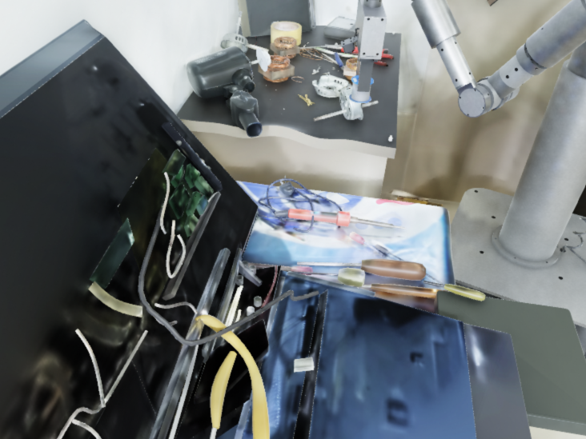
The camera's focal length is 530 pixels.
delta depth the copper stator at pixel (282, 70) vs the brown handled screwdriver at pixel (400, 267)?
about 52.1cm
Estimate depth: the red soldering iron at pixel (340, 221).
about 100.7cm
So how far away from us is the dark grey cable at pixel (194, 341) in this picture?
about 66.7cm
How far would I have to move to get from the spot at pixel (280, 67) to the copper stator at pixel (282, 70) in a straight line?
about 1.0cm
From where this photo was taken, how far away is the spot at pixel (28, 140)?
about 62.5cm
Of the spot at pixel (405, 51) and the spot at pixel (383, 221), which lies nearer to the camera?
the spot at pixel (383, 221)
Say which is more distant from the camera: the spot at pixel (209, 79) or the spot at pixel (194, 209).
the spot at pixel (209, 79)
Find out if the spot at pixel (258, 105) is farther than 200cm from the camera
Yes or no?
no
